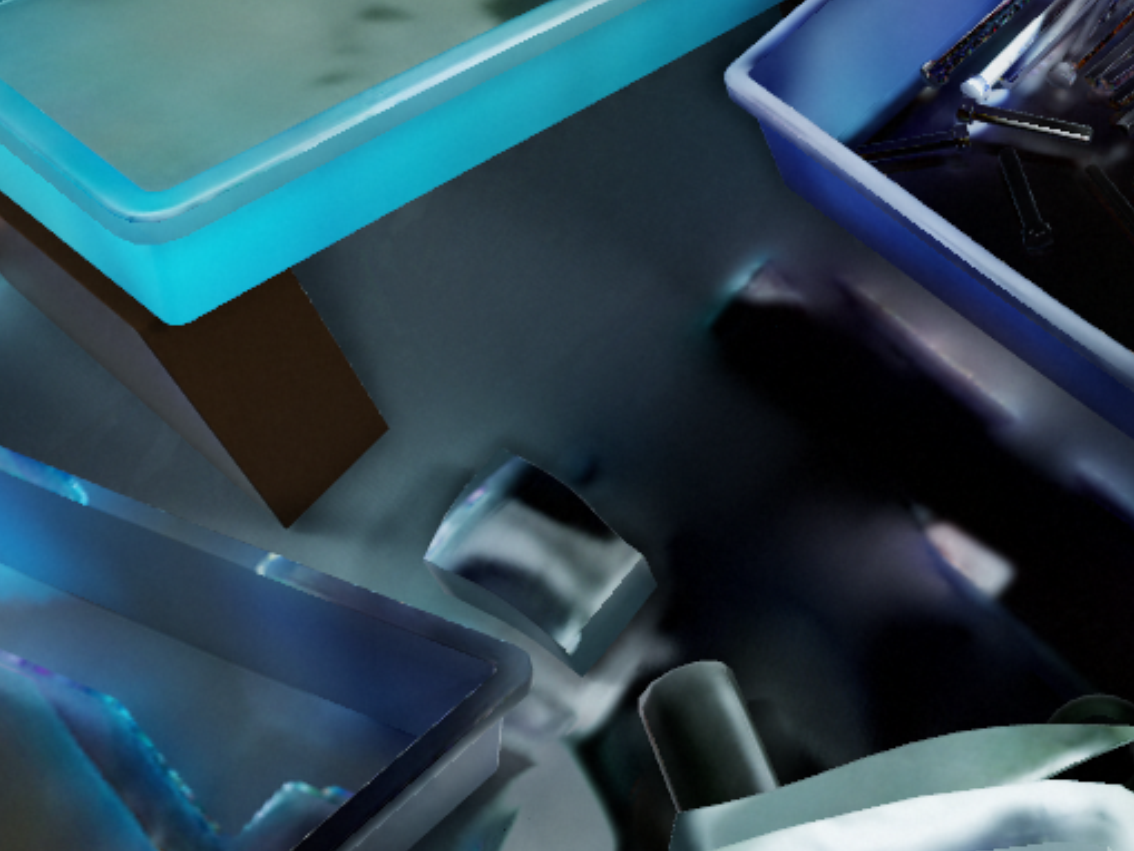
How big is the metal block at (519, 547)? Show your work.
Real span ≈ 7.7 cm
Opposite edges: (453, 503), (629, 621)
Span in the image = √((629 − 453)² + (621 − 503)²) = 212 px
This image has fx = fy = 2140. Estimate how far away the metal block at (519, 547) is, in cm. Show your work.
Distance = focal length × real span / span in the image = 2140 × 7.7 / 212 = 77.7 cm
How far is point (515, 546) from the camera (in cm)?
76.3
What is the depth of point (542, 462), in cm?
81.9
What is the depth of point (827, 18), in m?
0.835
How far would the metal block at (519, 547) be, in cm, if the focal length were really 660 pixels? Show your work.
Distance = focal length × real span / span in the image = 660 × 7.7 / 212 = 24.0 cm
